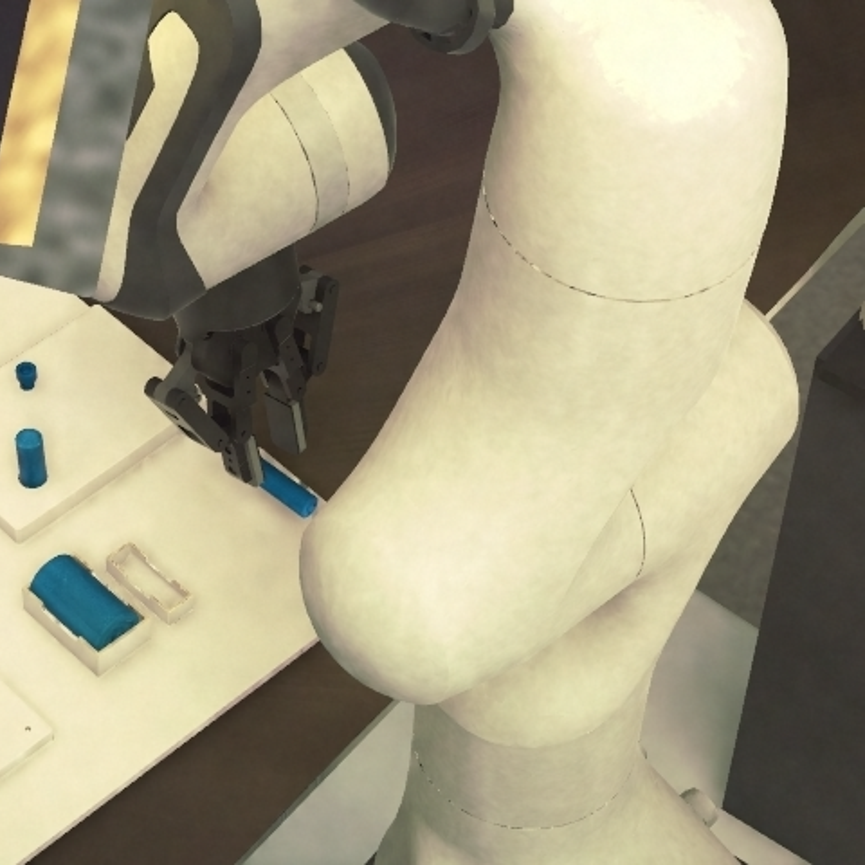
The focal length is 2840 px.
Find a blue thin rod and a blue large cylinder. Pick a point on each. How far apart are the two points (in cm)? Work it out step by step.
Blue thin rod: at (296, 494), depth ≈ 165.1 cm
Blue large cylinder: at (58, 595), depth ≈ 158.6 cm
Offset across the image ≈ 14.4 cm
Depth offset = 165.1 - 158.6 = 6.5 cm
Straight-line distance = √(offset across the image² + depth offset²) = √(14.4² + 6.5²) = 15.8 cm
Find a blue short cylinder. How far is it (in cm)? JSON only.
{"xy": [31, 455], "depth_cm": 163.4}
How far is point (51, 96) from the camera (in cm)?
105.4
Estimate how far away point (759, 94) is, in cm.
100.5
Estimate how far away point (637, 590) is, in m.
1.271
